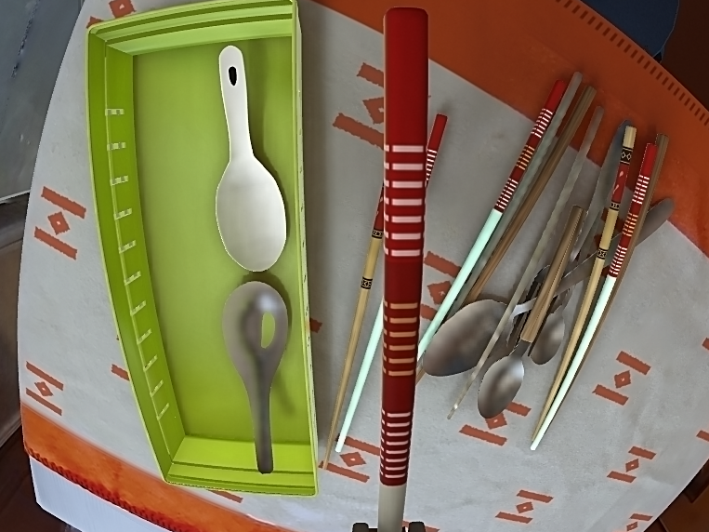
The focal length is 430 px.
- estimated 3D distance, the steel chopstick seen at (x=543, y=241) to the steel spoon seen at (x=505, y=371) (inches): 3.6
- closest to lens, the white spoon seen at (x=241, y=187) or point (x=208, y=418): white spoon seen at (x=241, y=187)
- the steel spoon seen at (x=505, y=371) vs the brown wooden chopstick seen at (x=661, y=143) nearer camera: brown wooden chopstick
